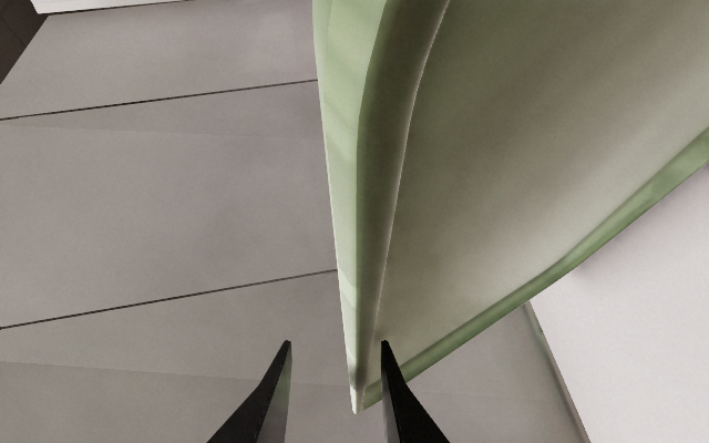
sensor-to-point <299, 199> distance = 582 millimeters
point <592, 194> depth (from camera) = 179 millimeters
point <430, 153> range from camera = 63 millimeters
